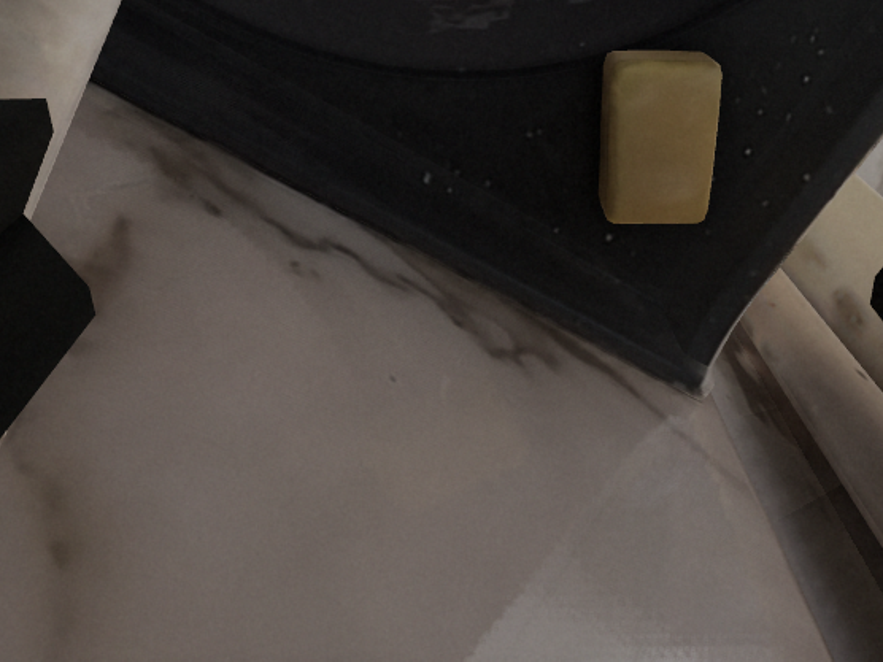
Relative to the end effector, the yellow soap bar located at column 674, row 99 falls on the right.
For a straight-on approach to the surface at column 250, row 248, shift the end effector 8.3 cm left and 10.8 cm down.
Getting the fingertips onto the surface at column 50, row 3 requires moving 6.8 cm left, 0.5 cm up and 5.9 cm forward.
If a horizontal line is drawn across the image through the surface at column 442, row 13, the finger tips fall below it.
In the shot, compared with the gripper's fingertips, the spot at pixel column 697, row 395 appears lower.
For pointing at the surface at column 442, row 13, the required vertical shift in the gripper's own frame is down.
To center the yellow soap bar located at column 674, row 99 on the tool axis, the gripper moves 7.8 cm right and 7.7 cm down.
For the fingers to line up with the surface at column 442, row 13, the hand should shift 2.3 cm left.
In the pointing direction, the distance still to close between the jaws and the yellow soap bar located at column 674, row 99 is 29.6 cm.
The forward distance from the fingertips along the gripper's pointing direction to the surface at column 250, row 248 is 21.3 cm.
